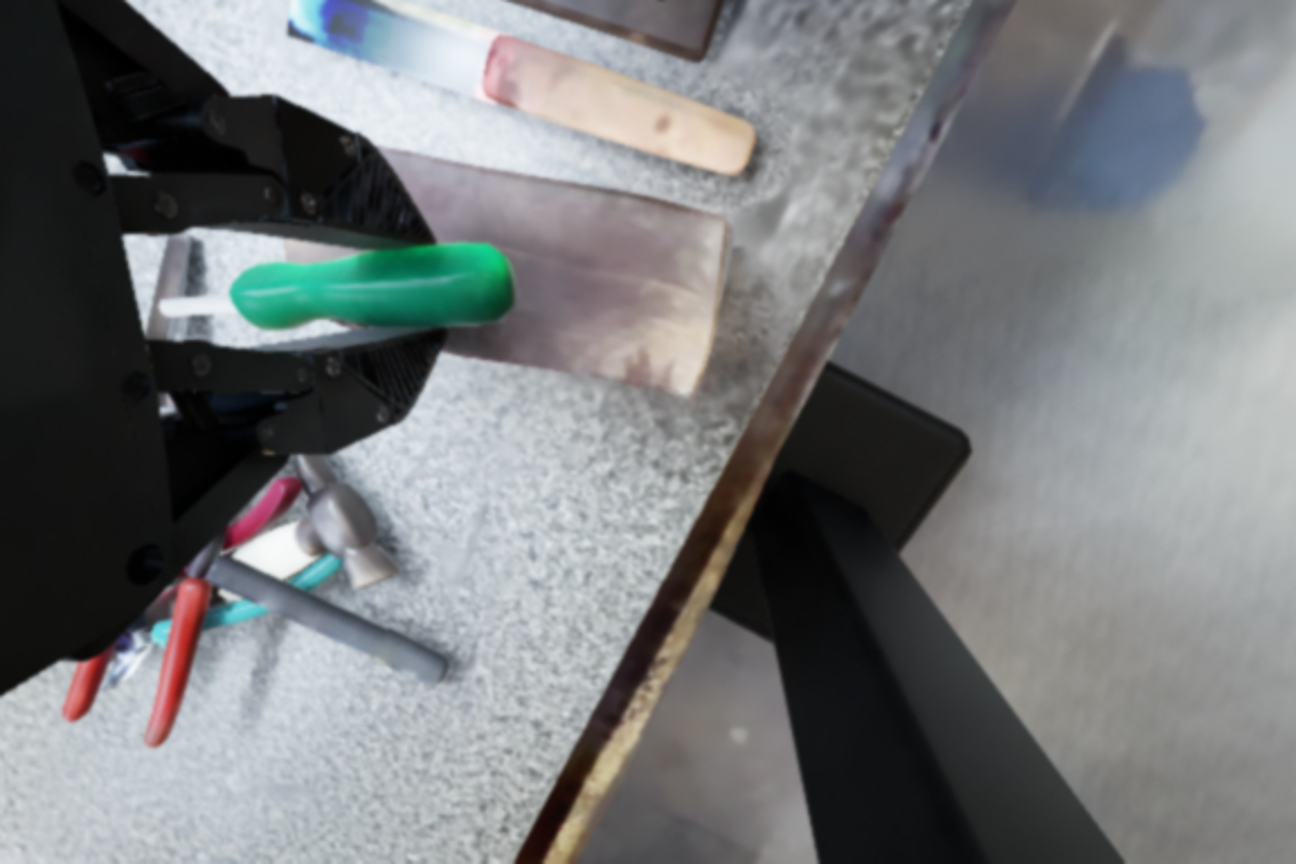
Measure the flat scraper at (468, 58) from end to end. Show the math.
Actual size ≈ 23.5 cm
Edge pixels: (290, 0), (751, 151)
Size in the image = √((751 - 290)² + (151 - 0)²) = 485 px
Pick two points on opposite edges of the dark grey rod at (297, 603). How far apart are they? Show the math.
Actual size ≈ 14.0 cm
Edge pixels: (214, 564), (445, 673)
Size in the image = √((445 - 214)² + (673 - 564)²) = 255 px
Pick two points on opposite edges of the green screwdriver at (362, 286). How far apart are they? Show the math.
Actual size ≈ 9.5 cm
Edge pixels: (229, 290), (514, 283)
Size in the image = √((514 - 229)² + (290 - 283)²) = 285 px
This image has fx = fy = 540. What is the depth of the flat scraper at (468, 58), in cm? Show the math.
Distance from the camera = focal length · actual size / size in the image = 540 · 23.5 / 485 = 26.2 cm
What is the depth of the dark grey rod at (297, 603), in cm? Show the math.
Distance from the camera = focal length · actual size / size in the image = 540 · 14.0 / 255 = 29.6 cm
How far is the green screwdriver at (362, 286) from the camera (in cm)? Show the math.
Distance from the camera = focal length · actual size / size in the image = 540 · 9.5 / 285 = 18.0 cm
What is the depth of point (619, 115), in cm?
24.6
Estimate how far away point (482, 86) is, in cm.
25.4
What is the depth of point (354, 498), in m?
0.31
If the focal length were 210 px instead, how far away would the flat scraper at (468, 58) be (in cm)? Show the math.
Distance from the camera = focal length · actual size / size in the image = 210 · 23.5 / 485 = 10.2 cm
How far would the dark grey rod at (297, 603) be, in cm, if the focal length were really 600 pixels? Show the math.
Distance from the camera = focal length · actual size / size in the image = 600 · 14.0 / 255 = 32.9 cm
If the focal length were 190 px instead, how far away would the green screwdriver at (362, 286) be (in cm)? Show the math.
Distance from the camera = focal length · actual size / size in the image = 190 · 9.5 / 285 = 6.3 cm
